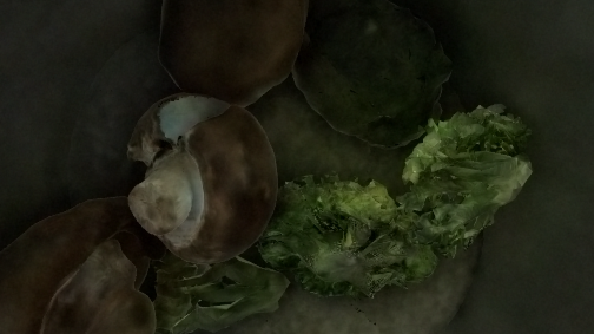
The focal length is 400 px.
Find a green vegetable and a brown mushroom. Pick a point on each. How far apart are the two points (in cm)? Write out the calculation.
Green vegetable: pixel (466, 189), depth: about 13.1 cm
Brown mushroom: pixel (231, 169), depth: about 11.3 cm
Difference in the image plane: about 7.3 cm
Depth difference = 13.1 - 11.3 = 1.8 cm
Distance = sqrt(difference in the image plane^2 + depth difference^2) = sqrt(7.3^2 + 1.8^2) = 7.5 cm
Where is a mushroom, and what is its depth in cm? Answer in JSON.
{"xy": [239, 34], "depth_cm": 11.7}
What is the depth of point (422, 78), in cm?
13.8
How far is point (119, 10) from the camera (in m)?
0.141
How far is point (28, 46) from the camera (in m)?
0.126
